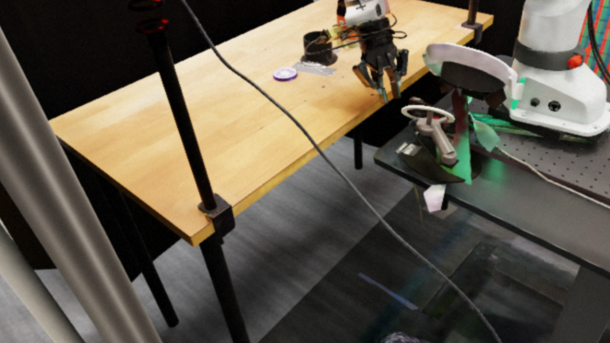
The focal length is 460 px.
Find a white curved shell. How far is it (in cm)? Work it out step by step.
Position in the image: (446, 57)
Edge pixels: (427, 45), (521, 98)
Apparent size = sqrt((521 - 427)^2 + (98 - 45)^2) = 108 px
Physical size: about 20.4 cm
Depth = focal length * physical size / apparent size = 460 * 20.4 / 108 = 86.9 cm
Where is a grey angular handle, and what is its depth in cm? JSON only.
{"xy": [422, 127], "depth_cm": 84.8}
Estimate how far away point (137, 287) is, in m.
1.743
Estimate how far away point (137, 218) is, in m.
1.709
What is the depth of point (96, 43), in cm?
137.2
